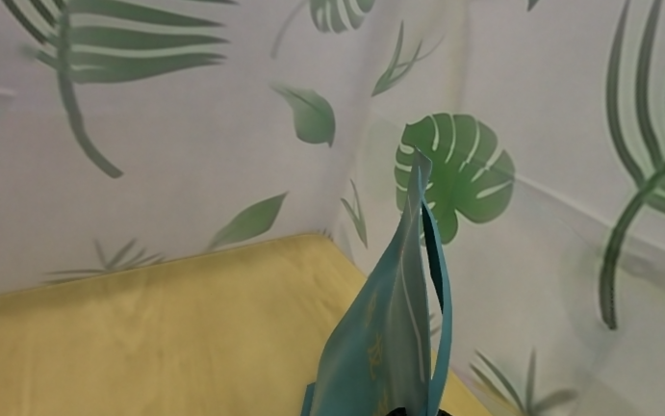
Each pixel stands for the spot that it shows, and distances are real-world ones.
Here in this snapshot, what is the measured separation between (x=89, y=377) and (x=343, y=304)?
0.718 ft

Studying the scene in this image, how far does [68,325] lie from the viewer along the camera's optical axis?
1.056 ft

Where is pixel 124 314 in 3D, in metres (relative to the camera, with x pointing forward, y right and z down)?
(0.336, -0.181, 0.099)

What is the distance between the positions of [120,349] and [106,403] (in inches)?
1.83

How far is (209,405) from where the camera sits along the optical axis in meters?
0.268

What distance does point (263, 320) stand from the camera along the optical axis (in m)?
0.344

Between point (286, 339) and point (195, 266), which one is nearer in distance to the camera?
point (286, 339)

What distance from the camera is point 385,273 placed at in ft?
0.657

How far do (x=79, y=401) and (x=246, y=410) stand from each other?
0.374ft

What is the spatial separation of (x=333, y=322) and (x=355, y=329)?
148 millimetres

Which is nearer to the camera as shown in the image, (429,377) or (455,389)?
(429,377)

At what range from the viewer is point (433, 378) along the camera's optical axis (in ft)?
0.272

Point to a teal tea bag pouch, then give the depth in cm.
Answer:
(382,365), 15.3 cm

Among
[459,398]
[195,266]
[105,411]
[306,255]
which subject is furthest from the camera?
[306,255]

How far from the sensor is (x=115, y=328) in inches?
12.67

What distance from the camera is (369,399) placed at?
0.518 ft

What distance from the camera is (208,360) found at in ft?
0.987

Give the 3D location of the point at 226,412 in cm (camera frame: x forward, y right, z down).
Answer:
(26.5, -7.0, 15.7)
